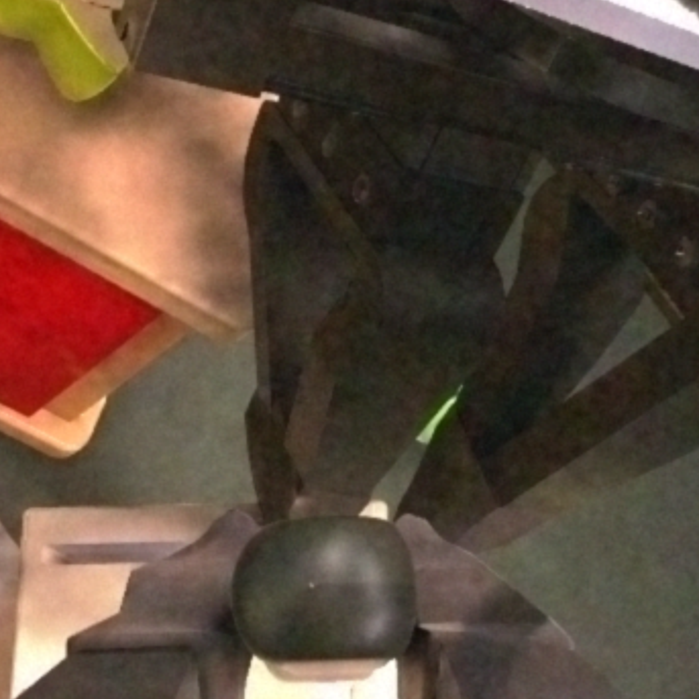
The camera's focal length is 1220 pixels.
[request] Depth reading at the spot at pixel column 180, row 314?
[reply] Around 251mm.
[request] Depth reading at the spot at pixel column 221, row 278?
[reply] Around 251mm.
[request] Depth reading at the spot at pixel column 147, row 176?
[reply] Around 249mm.
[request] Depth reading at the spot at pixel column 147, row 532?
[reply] Around 221mm.
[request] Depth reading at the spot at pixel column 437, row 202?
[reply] Around 153mm.
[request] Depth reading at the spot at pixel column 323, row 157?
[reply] Around 166mm.
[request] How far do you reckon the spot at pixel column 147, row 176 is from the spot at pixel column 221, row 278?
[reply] The distance is about 26mm.
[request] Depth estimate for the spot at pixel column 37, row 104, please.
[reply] Maybe 240mm.
